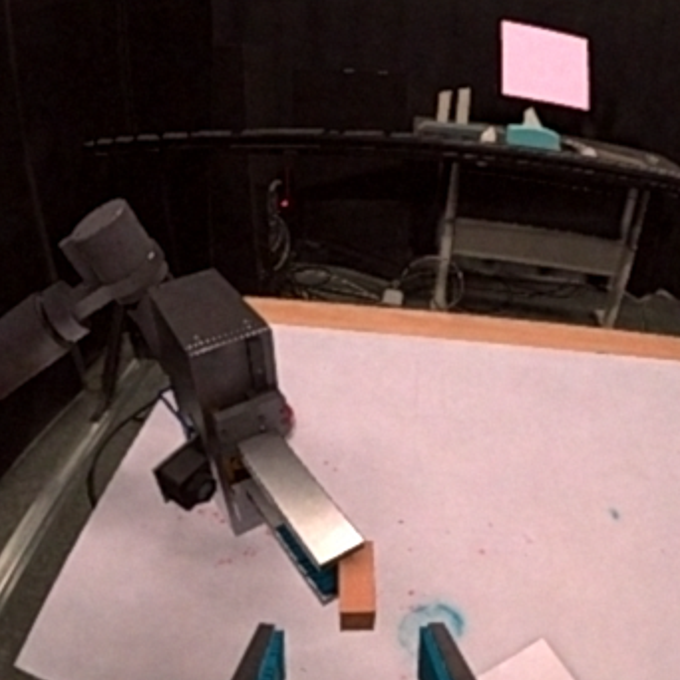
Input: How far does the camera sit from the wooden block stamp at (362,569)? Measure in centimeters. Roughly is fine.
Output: Approx. 19 cm.
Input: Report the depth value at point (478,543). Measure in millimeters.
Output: Approx. 384 mm.
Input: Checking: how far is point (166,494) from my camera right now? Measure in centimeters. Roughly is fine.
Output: Approx. 25 cm.
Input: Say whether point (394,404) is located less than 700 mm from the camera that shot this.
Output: Yep.
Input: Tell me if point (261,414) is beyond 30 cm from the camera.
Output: Nope.
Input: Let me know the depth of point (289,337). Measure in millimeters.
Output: Approx. 640 mm.
